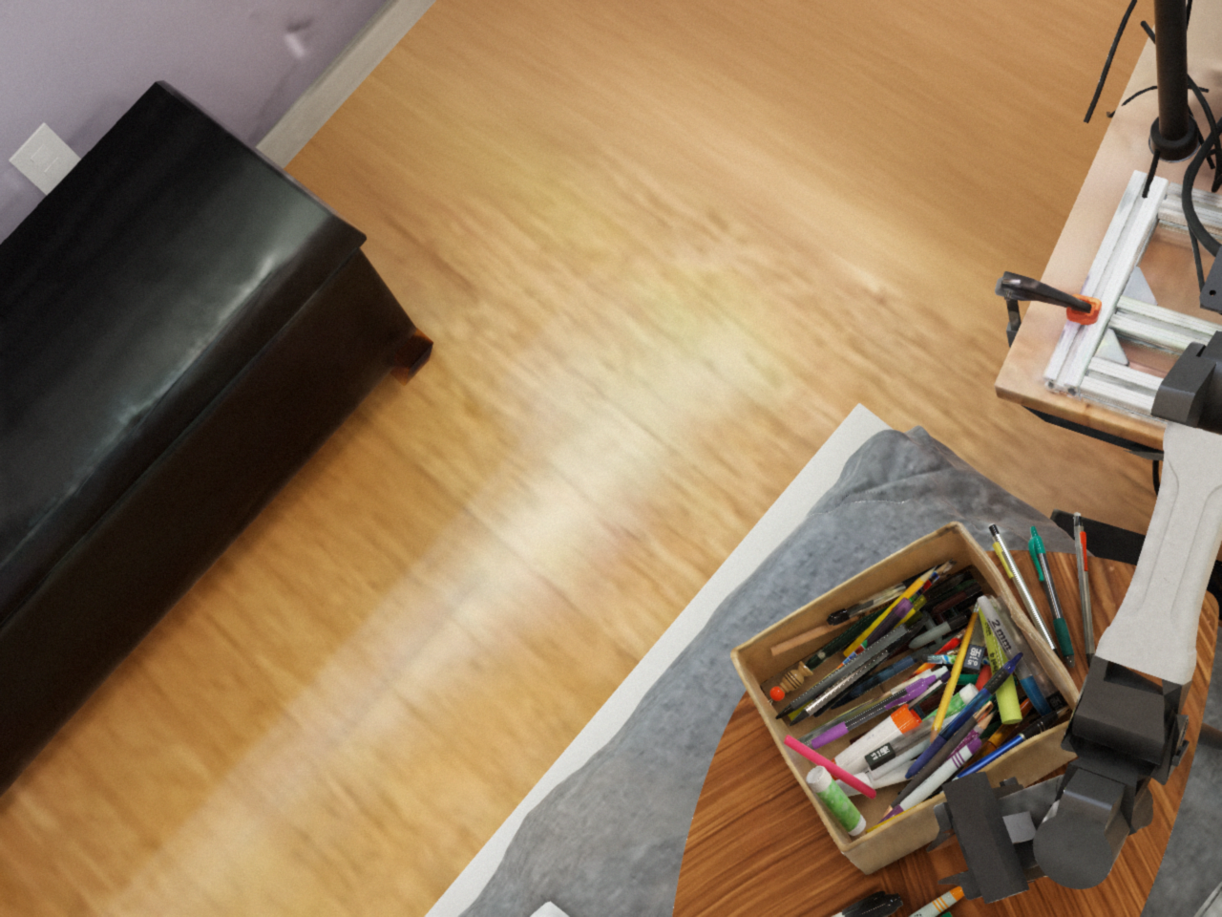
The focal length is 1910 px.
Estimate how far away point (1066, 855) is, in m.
1.358
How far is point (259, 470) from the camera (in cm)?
295.5
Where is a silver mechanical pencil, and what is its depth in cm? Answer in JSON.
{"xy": [1040, 624], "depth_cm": 168.2}
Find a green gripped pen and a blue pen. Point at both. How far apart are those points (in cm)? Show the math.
Green gripped pen: at (1063, 640), depth ~ 166.9 cm
Blue pen: at (960, 721), depth ~ 161.7 cm
Gap across the image ~ 11.7 cm
Depth gap = 166.9 - 161.7 = 5.2 cm
Distance = sqrt(gap across the image**2 + depth gap**2) = sqrt(11.7**2 + 5.2**2) = 12.8 cm
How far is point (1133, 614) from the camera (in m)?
1.380
